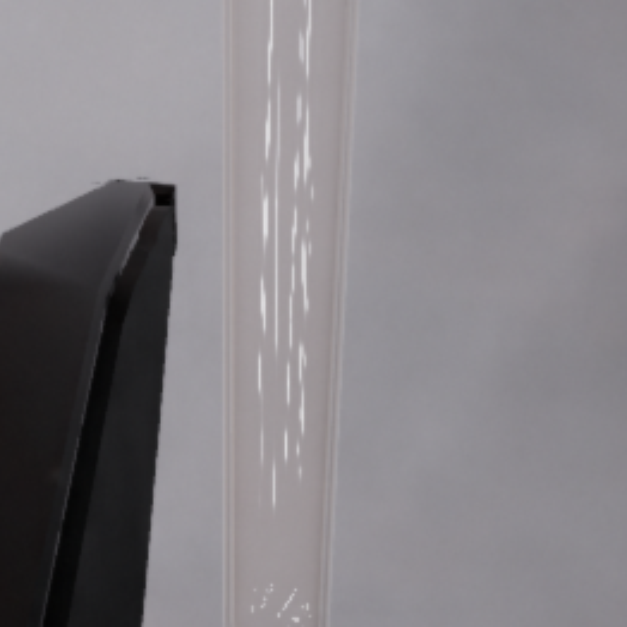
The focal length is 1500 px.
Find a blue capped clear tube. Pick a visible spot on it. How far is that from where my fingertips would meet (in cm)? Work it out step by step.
Where the fingertips would meet: at (433, 209), depth ≈ 10.8 cm
Blue capped clear tube: at (269, 137), depth ≈ 13.8 cm
Ahead = object depth − fingertip depth = 13.8 − 10.8 = 3.0 cm
Right of the fingertips ≈ -1.3 cm
Down from the fingertips ≈ -0.6 cm
Straight-line distance = √(ahead² + right² + down²) = √(3.0² + (-1.3)² + (-0.6)²) = 3.3 cm
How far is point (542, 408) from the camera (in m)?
0.16
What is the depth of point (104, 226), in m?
0.09
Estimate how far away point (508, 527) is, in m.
0.17
